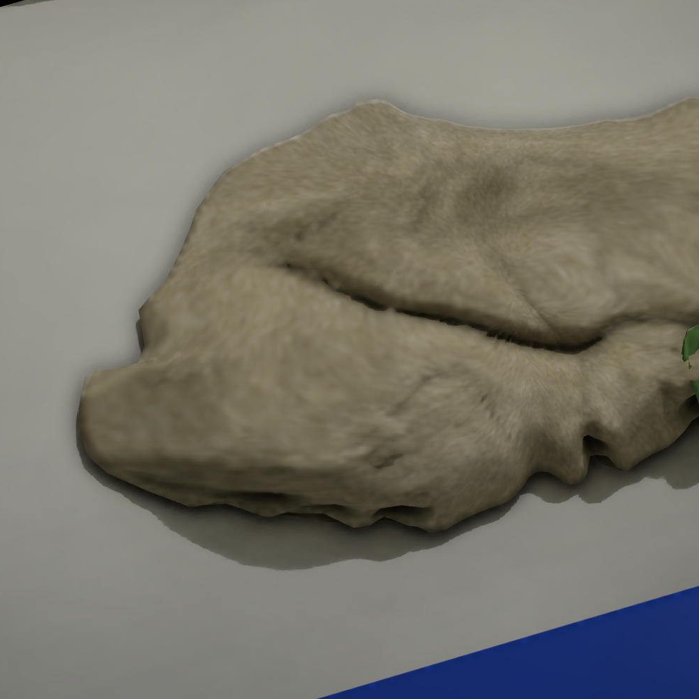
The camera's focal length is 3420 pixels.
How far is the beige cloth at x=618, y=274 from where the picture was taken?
~0.836 m.
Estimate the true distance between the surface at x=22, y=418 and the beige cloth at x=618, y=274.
~0.151 m.
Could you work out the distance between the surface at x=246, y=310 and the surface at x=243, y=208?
~0.036 m.
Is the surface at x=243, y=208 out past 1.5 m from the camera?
No.
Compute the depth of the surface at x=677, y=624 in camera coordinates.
~0.697 m.
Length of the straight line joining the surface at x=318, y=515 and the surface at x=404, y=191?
~0.083 m.
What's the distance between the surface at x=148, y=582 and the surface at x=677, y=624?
~0.172 m.
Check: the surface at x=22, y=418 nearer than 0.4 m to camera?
No.
